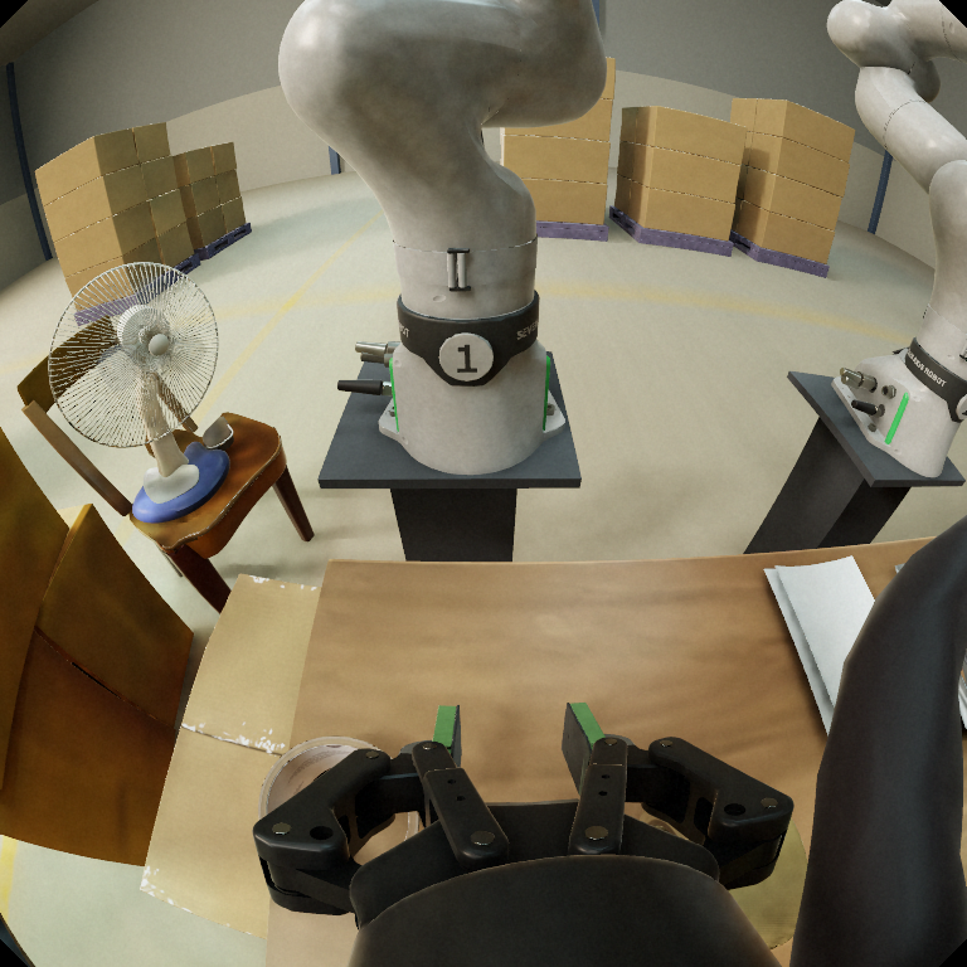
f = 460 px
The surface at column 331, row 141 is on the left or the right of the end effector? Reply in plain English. Aligning the TCP with the surface at column 331, row 141 requires a shift to the left.
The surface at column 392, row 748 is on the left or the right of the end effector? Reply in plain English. Aligning the TCP with the surface at column 392, row 748 requires a shift to the left.
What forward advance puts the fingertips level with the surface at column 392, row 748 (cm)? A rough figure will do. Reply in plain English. Along the tool axis, the surface at column 392, row 748 sits beyond the tool tip by 7 cm.
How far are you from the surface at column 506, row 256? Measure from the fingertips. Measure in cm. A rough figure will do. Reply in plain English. The surface at column 506, row 256 lies roughly 29 cm from the fingertips.
